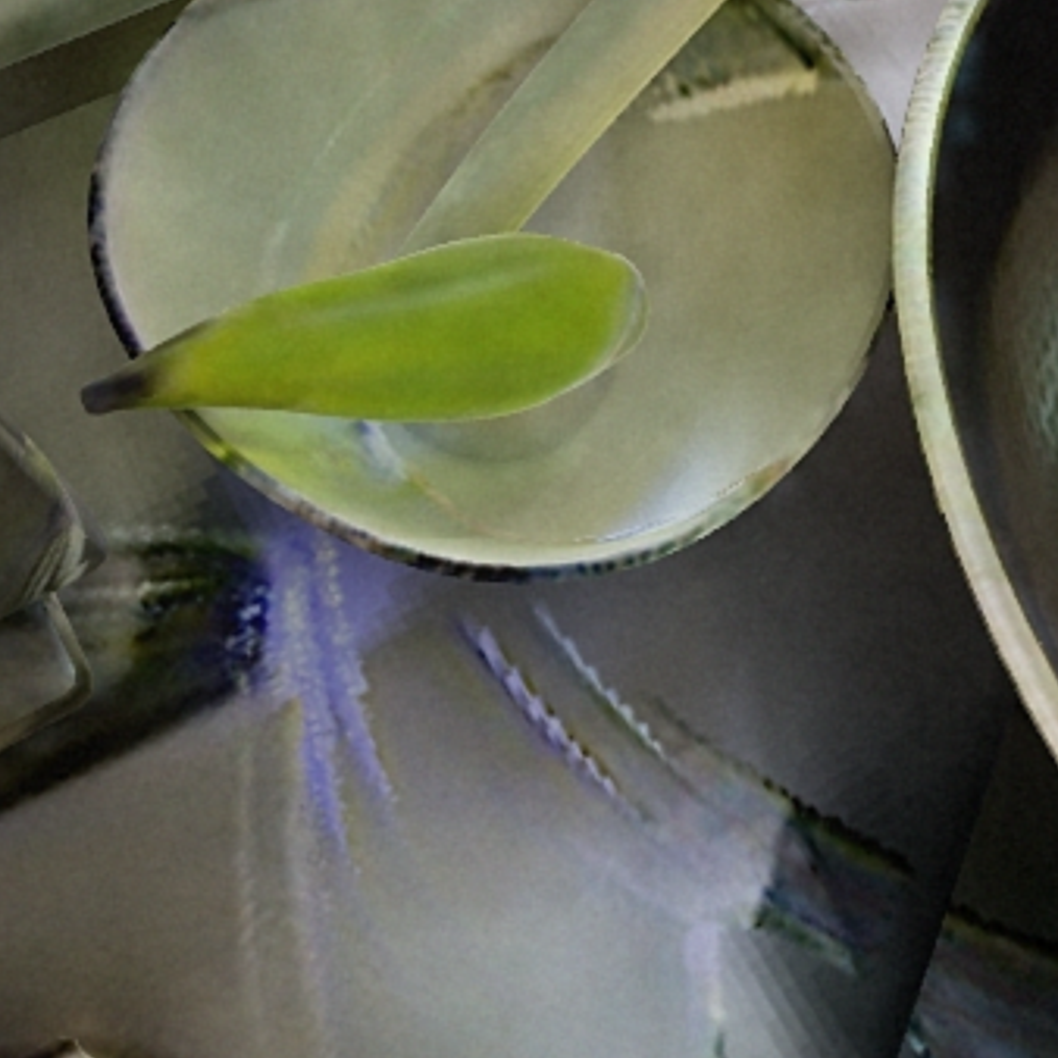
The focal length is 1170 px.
### Let's figure out how wide the green pepper at pixel x=298, y=352 is. In cm, please.
2.6 cm

